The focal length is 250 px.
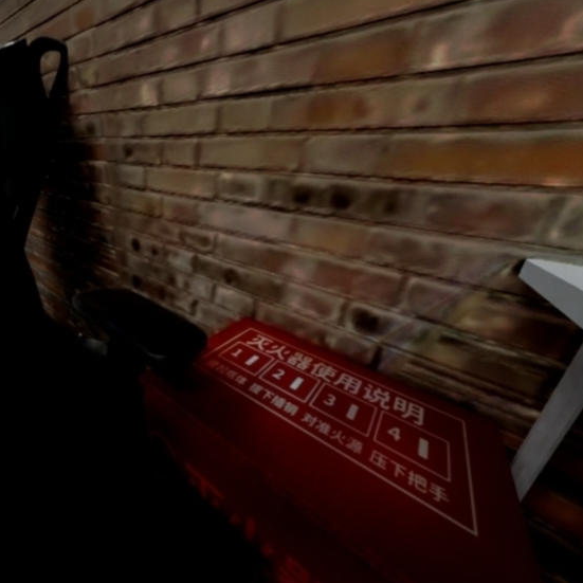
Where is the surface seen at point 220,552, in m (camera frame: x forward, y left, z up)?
(0.256, 0.078, -0.264)

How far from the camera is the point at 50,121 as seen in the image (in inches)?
22.11

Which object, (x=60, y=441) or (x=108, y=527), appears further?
(x=60, y=441)

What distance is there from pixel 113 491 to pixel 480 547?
0.365 meters

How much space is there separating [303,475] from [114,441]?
0.896 feet

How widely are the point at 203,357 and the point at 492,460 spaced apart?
375 mm

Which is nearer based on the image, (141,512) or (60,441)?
(141,512)

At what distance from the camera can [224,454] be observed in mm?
277

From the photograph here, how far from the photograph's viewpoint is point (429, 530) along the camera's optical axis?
23.0cm

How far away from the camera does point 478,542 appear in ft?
0.758

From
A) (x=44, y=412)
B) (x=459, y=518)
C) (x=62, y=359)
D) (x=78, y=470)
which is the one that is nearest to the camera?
(x=459, y=518)

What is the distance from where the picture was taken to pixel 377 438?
306mm

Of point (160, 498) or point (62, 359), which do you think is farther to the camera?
point (62, 359)

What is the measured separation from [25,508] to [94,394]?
168mm

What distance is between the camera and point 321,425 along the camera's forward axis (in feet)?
1.009

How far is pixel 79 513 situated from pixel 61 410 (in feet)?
0.570

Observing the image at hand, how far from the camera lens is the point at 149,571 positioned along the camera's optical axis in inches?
9.08

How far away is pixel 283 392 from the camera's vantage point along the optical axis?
34.7cm

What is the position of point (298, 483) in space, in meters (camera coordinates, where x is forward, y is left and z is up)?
(0.242, -0.001, -0.178)

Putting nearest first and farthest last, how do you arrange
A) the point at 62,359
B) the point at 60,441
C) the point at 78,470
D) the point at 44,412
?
the point at 78,470 → the point at 60,441 → the point at 44,412 → the point at 62,359

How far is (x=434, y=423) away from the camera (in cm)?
34.5

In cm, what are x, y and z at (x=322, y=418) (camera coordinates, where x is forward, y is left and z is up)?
(31.8, -2.9, -15.4)

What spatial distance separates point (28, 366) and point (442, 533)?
0.556 meters
